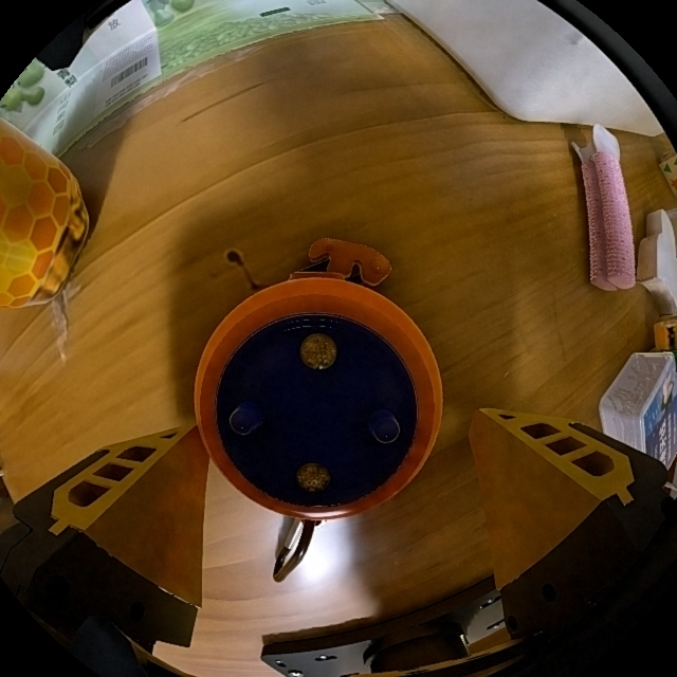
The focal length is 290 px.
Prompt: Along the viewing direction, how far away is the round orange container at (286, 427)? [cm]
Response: 7.3

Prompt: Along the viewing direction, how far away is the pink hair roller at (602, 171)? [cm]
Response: 9.3

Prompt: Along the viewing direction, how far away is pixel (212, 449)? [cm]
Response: 7.2

